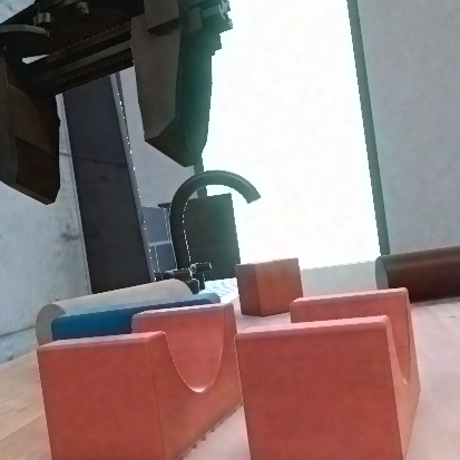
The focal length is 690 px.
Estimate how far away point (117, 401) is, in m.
0.152
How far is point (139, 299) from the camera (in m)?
0.352
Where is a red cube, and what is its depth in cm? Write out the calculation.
Position in the image: (272, 285)
Edges: (238, 292), (301, 283)
Size in pixels = √((301 - 238)² + (292 - 283)²) = 64 px
Real size ≈ 3.8 cm
Distance = focal length × real size / size in pixels = 690 × 3.8 / 64 = 41.0 cm
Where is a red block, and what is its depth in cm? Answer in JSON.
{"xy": [330, 393], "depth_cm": 13.2}
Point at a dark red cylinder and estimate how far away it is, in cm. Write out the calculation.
Position in the image: (444, 276)
Edges: (429, 249), (436, 300)
Size in pixels = √((436 - 429)² + (300 - 249)²) = 51 px
Real size ≈ 2.6 cm
Distance = focal length × real size / size in pixels = 690 × 2.6 / 51 = 35.2 cm
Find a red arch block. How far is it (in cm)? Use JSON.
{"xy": [138, 413], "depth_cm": 15.0}
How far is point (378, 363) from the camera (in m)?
0.129
